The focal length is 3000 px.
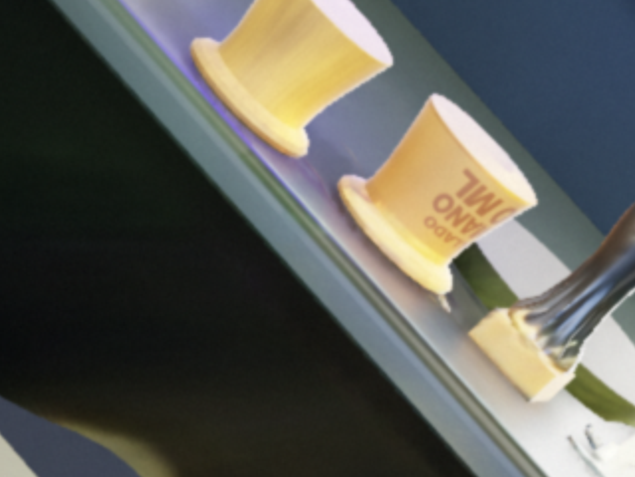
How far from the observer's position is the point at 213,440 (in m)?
1.678

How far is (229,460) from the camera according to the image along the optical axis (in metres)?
1.676

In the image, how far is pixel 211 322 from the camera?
1676 mm

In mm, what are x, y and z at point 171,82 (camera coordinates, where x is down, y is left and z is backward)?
(-87, 81, -1673)

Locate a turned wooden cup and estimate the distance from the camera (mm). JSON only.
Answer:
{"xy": [308, 48], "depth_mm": 1670}

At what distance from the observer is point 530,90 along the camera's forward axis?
2319 mm

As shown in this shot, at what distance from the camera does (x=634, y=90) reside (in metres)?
2.297

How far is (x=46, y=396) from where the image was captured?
1.704 metres

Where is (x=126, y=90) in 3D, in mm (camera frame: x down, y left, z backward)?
(-83, 107, -1685)

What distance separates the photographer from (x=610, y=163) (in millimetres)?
2305

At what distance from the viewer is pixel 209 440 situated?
5.507ft
